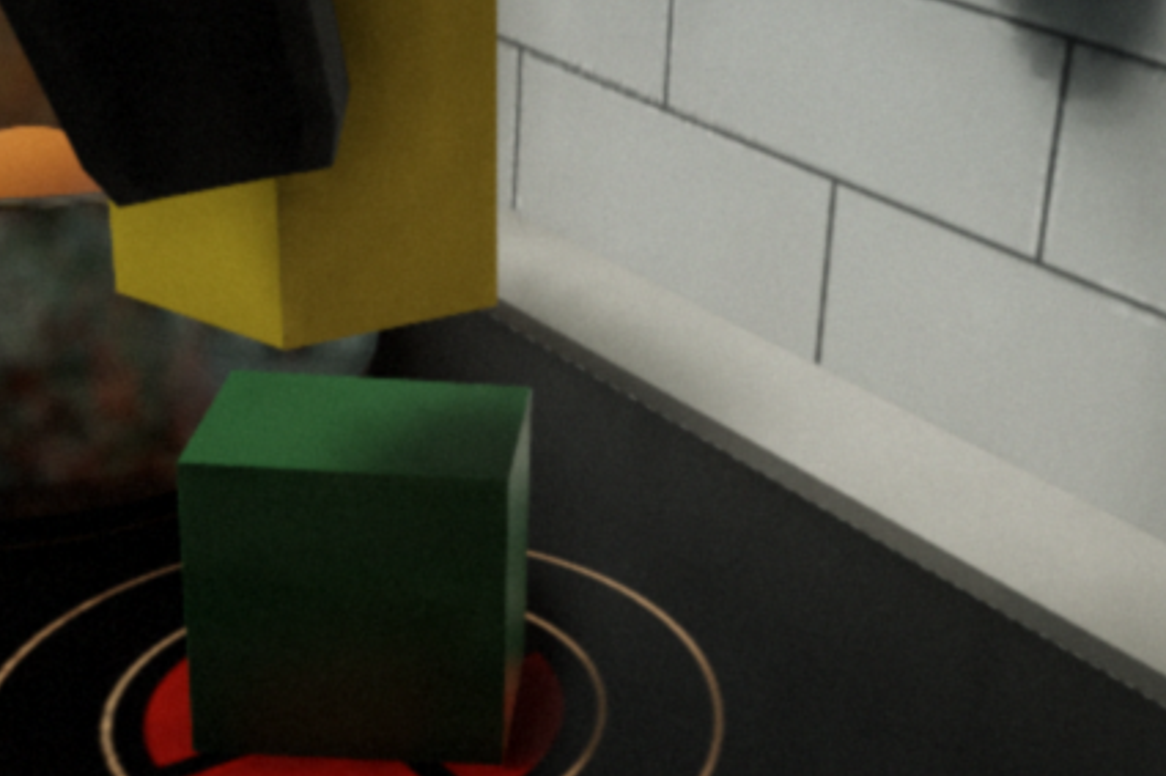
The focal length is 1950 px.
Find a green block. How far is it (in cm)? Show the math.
Location: (333, 640)
Opposite edges: (342, 759), (357, 378)
Size in the image = √((357 − 342)² + (759 − 378)²) = 381 px
Physical size ≈ 4.6 cm
Depth = focal length × physical size / size in the image = 1950 × 4.6 / 381 = 23.5 cm
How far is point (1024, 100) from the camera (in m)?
0.315
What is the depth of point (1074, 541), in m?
0.310
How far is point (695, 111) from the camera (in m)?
0.377
